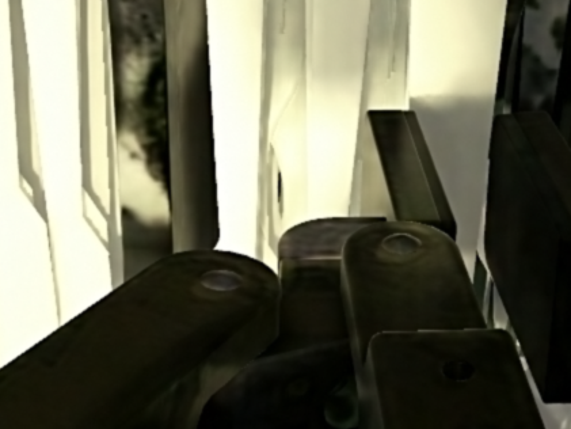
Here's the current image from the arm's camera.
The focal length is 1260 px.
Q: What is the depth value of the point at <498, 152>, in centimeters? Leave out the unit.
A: 16.5
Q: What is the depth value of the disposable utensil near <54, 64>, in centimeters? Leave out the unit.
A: 29.6
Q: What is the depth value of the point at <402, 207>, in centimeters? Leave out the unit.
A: 13.7
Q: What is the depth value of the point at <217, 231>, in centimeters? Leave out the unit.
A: 35.7
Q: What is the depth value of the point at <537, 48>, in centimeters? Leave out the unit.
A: 32.1
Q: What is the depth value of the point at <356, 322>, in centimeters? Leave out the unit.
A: 11.4
